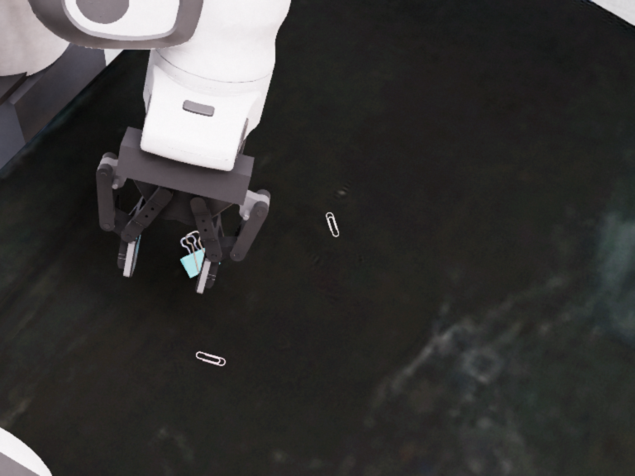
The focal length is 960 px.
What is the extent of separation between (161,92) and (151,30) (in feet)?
0.179

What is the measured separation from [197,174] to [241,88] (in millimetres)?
67

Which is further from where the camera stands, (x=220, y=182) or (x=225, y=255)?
(x=225, y=255)

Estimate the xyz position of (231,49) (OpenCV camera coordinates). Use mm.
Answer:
(-57, -126, 644)

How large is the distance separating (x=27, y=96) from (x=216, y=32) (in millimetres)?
430

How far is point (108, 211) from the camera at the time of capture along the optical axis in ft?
2.491

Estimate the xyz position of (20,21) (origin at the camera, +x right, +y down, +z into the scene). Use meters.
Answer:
(-0.290, -0.212, 0.938)

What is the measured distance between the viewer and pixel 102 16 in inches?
23.39

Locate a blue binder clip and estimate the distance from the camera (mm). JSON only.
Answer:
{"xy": [189, 262], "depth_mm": 904}

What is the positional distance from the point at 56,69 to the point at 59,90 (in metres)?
0.035

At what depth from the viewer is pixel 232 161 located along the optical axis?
0.642 meters

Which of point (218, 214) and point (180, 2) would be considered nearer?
point (180, 2)

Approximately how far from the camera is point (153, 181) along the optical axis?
662 mm

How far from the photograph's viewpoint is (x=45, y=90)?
1.021 m

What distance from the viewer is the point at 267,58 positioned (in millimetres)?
669

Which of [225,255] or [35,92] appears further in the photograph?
[35,92]

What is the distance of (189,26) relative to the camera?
2.028ft

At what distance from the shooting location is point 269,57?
0.672 meters
